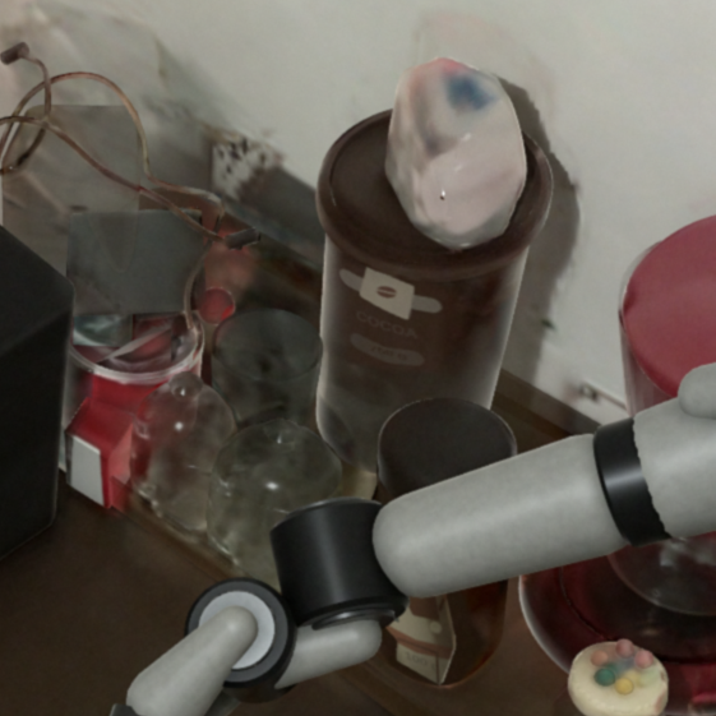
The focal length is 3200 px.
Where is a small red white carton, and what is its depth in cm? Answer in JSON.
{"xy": [88, 474], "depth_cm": 217.3}
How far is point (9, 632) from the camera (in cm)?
209.9
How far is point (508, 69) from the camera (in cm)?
216.2
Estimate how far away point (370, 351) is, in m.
2.122
